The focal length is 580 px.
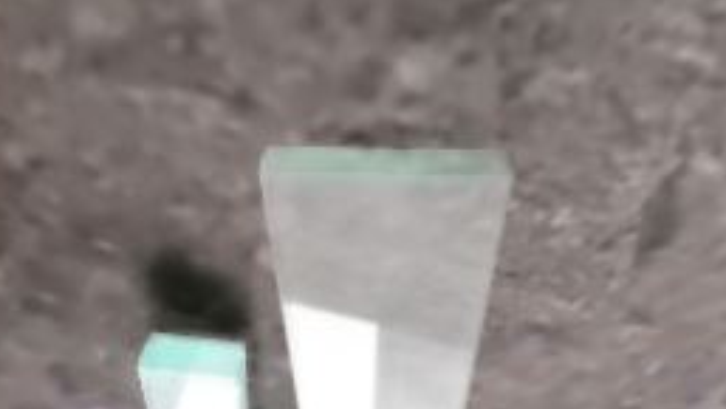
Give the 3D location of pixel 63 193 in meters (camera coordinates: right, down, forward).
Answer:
(-0.077, -0.001, 0.153)

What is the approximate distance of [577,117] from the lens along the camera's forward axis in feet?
0.435

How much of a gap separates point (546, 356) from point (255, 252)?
97 mm

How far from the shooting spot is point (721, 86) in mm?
127

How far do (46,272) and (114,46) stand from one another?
78 millimetres

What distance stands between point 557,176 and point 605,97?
21mm

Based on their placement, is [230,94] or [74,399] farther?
[74,399]

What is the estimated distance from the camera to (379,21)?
0.123m

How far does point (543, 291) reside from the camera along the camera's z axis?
6.44 inches

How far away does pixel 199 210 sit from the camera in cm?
15.4

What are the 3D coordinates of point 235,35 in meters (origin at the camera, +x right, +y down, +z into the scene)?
(-0.026, -0.033, 0.127)

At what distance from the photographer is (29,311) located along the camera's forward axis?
0.593 ft

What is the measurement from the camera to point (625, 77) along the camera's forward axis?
127 mm

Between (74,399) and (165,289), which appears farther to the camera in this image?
(74,399)

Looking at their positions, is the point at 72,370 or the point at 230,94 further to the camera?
the point at 72,370

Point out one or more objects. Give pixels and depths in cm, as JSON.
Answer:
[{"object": "clear glass strip", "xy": [340, 255], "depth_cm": 7.5}]

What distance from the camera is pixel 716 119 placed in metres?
0.131

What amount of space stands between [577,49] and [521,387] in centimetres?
11.5
